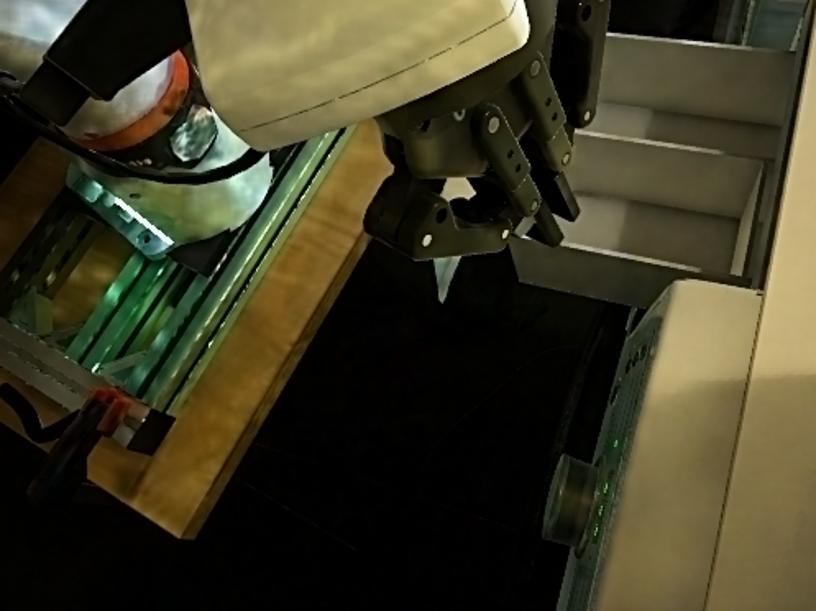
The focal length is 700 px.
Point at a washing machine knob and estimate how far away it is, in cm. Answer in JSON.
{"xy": [565, 526], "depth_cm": 39.6}
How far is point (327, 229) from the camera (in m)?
0.709
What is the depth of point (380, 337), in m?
1.511
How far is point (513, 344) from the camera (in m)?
1.440
